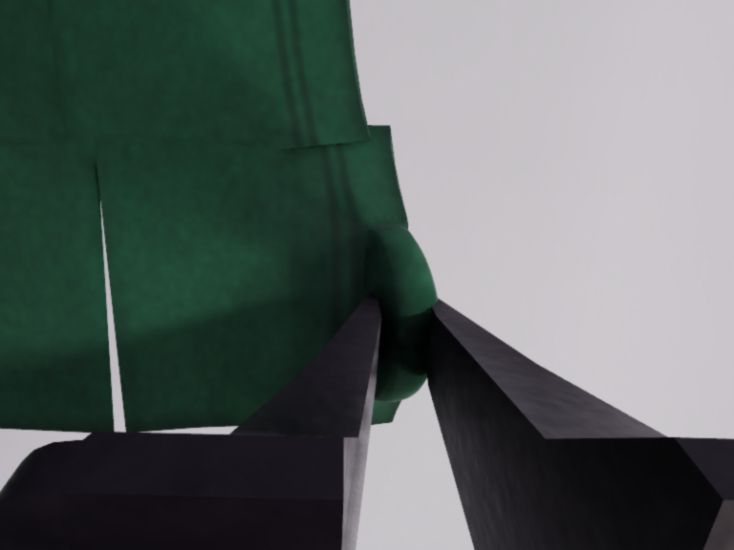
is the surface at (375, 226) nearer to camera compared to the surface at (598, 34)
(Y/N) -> Y
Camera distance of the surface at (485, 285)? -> Around 441 millimetres
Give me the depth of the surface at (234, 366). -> Around 133 millimetres
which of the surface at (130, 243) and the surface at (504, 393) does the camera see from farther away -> The surface at (130, 243)
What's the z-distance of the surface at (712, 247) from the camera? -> Around 464 millimetres
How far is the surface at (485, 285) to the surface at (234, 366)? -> Around 341 millimetres
